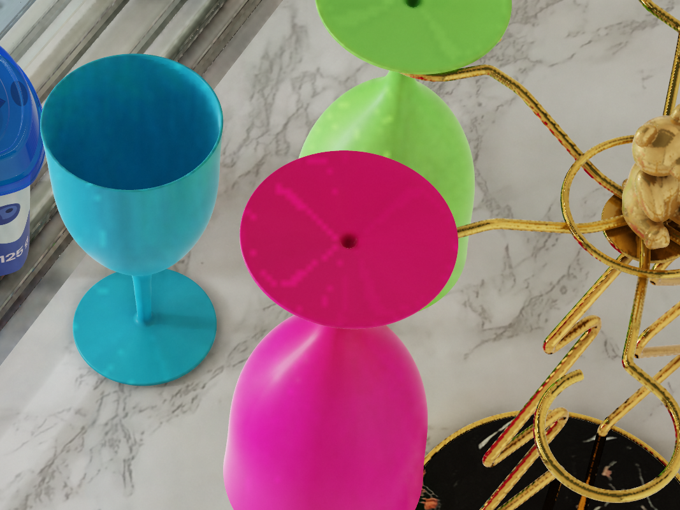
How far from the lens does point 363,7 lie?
2.350ft

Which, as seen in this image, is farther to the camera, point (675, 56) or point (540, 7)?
point (540, 7)

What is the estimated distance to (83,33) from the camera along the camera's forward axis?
1.12 m

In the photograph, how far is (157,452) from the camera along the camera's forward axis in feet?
3.12

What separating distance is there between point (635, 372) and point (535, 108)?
0.12 metres

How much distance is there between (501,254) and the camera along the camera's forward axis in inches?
40.75

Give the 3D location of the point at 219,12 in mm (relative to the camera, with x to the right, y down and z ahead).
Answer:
(-74, -150, 1160)

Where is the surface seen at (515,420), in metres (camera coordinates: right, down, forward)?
(0.069, 0.065, 0.739)

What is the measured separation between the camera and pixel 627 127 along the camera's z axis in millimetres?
1095

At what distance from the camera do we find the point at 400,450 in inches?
28.42

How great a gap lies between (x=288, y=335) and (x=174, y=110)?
0.756 feet

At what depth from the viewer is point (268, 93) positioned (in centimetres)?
109.7

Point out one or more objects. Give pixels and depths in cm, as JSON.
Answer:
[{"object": "gold wine glass rack", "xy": [658, 192], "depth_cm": 66.5}, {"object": "blue wine glass", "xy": [100, 144], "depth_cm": 92.3}, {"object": "pink wine glass", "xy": [305, 227], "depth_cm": 65.4}]

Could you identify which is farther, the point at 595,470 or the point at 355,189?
the point at 595,470

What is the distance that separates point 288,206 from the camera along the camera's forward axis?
25.88 inches

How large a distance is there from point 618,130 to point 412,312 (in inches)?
19.23

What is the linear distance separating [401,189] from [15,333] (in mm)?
404

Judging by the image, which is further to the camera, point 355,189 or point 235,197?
point 235,197
